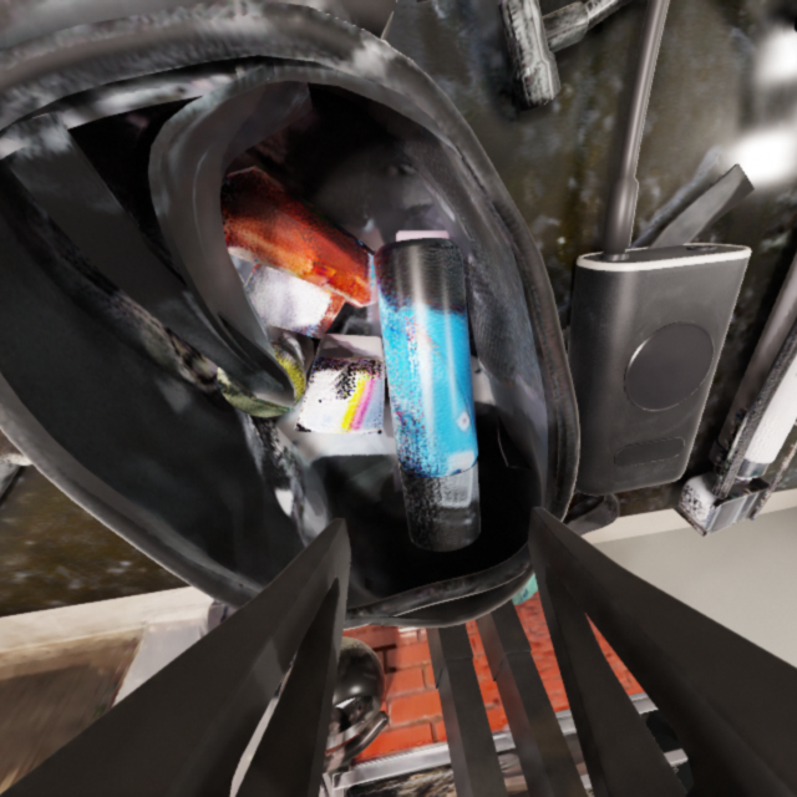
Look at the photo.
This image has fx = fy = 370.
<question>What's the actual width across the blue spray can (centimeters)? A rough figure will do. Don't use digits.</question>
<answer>three centimetres</answer>
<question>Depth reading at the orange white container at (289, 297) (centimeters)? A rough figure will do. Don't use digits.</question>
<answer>fourteen centimetres</answer>
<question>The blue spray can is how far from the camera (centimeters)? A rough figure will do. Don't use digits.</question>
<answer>thirteen centimetres</answer>
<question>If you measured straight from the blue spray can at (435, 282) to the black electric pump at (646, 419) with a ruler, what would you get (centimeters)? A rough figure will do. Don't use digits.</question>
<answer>fourteen centimetres</answer>
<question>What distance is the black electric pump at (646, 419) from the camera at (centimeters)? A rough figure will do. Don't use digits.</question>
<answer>twenty centimetres</answer>
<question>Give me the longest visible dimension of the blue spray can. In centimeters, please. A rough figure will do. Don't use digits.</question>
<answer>twelve centimetres</answer>
